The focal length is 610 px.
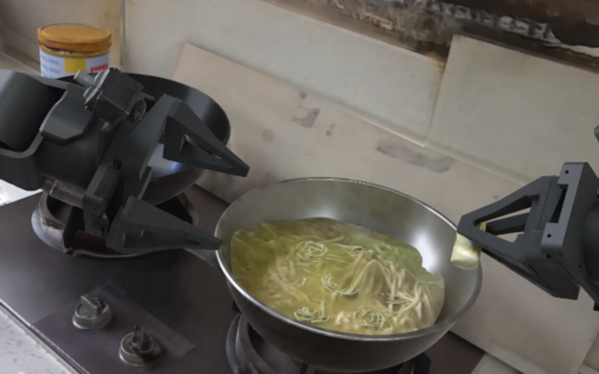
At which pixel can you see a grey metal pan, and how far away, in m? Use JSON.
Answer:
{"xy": [367, 222], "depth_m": 0.821}

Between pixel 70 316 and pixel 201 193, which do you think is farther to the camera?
pixel 201 193

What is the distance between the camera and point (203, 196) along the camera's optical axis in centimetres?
104.2

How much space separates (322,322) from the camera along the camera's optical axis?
64.8 cm

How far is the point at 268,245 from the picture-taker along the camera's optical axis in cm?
75.2

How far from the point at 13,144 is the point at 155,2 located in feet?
2.496

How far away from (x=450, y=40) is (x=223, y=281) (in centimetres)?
45.2

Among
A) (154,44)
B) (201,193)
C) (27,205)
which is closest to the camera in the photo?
(27,205)

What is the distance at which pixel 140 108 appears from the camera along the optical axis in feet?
1.299

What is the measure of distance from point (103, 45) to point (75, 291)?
0.541 m

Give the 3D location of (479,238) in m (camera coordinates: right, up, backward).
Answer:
(0.131, -0.037, -0.442)

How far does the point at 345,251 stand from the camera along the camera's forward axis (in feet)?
2.519

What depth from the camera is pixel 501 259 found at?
449mm

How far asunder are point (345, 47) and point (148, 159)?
1.635ft

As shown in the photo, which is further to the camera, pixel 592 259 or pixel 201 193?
pixel 201 193

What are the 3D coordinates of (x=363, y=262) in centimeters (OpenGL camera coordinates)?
(7.4, -8.8, -70.6)

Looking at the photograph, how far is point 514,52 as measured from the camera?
73.5 cm

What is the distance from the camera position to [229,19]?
3.338ft

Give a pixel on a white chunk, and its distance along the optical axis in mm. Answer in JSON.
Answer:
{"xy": [470, 260], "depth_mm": 449}

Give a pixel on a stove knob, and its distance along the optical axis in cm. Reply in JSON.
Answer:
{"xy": [140, 350], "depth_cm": 69.6}
